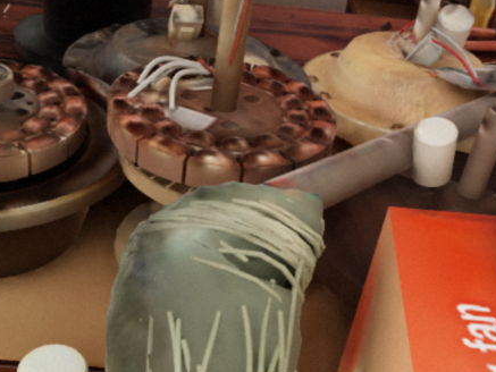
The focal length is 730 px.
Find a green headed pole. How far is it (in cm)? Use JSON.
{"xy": [199, 288], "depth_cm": 27.2}
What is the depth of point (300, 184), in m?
0.347
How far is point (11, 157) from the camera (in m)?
0.386
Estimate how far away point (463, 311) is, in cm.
26.7
